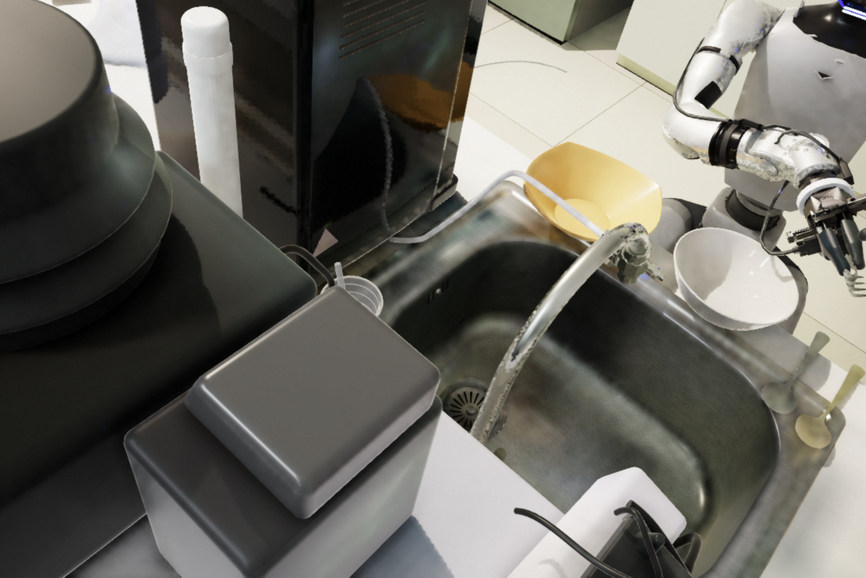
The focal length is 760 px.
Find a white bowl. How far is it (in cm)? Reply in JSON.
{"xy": [720, 268], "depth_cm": 106.3}
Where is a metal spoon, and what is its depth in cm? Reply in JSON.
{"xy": [818, 429], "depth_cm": 92.9}
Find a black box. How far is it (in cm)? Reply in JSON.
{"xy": [353, 448], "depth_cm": 33.6}
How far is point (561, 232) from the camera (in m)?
1.089
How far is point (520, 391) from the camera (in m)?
1.141
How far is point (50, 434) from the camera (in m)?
0.376
